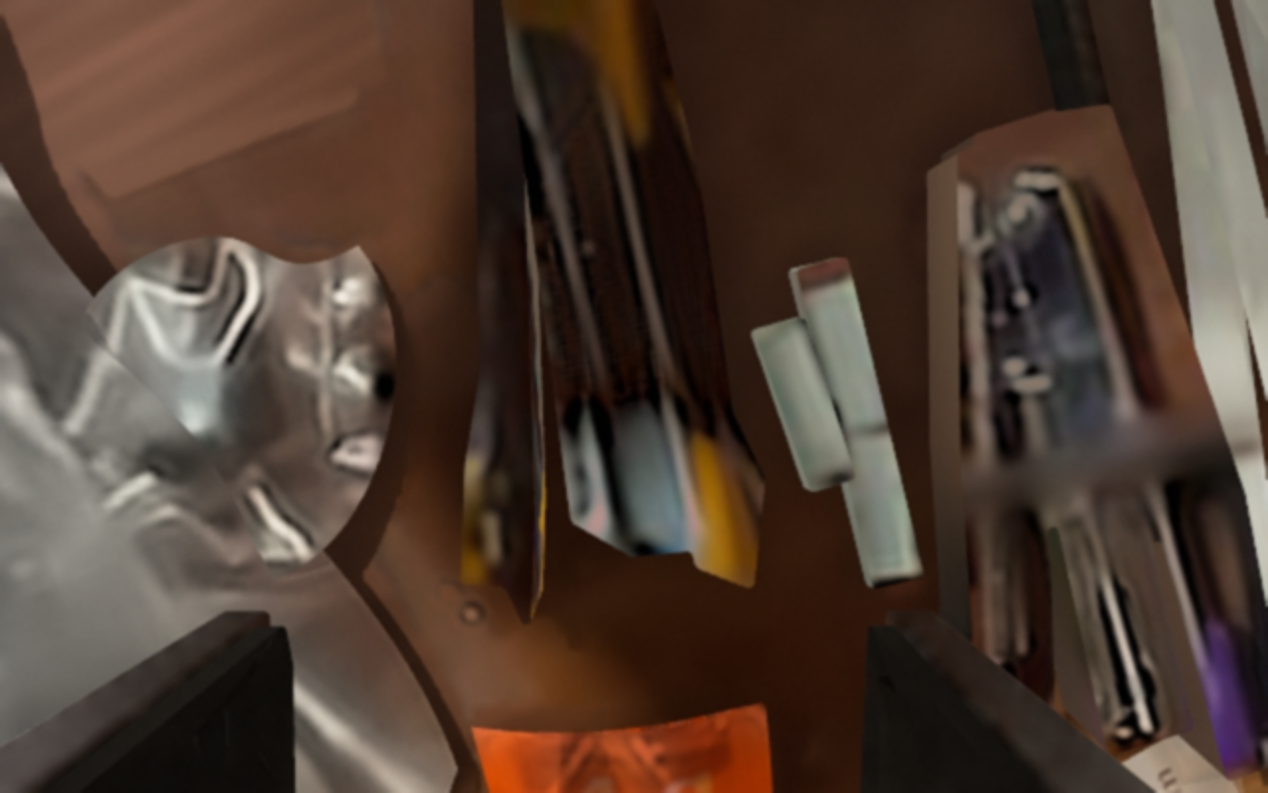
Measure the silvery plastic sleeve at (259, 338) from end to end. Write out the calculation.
Actual size ≈ 4.8 cm
Edges: (184, 240), (370, 481)
Size in pixels = √((370 - 184)² + (481 - 240)²) = 304 px
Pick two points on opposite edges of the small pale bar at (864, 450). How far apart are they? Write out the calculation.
Actual size ≈ 5.6 cm
Edges: (817, 261), (897, 582)
Size in pixels = √((897 - 817)² + (582 - 261)²) = 331 px
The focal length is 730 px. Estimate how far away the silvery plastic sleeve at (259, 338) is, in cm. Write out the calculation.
Depth = focal length × actual size / size in pixels = 730 × 4.8 / 304 = 11.5 cm
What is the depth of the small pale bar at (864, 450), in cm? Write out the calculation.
Depth = focal length × actual size / size in pixels = 730 × 5.6 / 331 = 12.4 cm
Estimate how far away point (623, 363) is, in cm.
10.9
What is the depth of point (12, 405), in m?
0.096
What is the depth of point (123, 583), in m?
0.100
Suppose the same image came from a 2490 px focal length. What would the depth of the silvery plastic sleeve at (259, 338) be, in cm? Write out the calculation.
Depth = focal length × actual size / size in pixels = 2490 × 4.8 / 304 = 39.3 cm
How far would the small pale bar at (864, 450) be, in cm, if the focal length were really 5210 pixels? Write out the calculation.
Depth = focal length × actual size / size in pixels = 5210 × 5.6 / 331 = 88.1 cm
